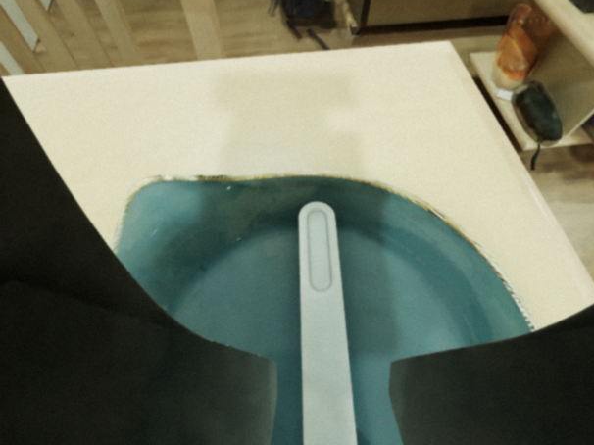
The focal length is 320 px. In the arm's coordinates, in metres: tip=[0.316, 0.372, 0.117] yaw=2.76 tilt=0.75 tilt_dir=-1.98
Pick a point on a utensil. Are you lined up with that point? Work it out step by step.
Utensil: pixel (317, 294)
Spot straight below the gripper: (326, 378)
Offset right in the picture ≈ -0.003 m
Offset up in the picture ≈ 0.032 m
Picture right, in the arm's axes = (cos(yaw), sin(yaw)) = (cos(2.76), sin(2.76)) = (-0.928, 0.372)
Picture up, in the arm's axes = (-sin(yaw), cos(yaw)) = (-0.372, -0.928)
Move = offset right * picture right + offset up * picture up = -0.003 * (-0.928, 0.372) + 0.032 * (-0.372, -0.928) = (-0.009, -0.031) m
Target = tip + move = (0.316, 0.372) + (-0.009, -0.031) = (0.307, 0.341) m
Distance to move = sqrt((-0.009)^2 + (-0.031)^2) = 0.032 m
Lined up (within 0.02 m)? 0.032 >= 0.02, so no
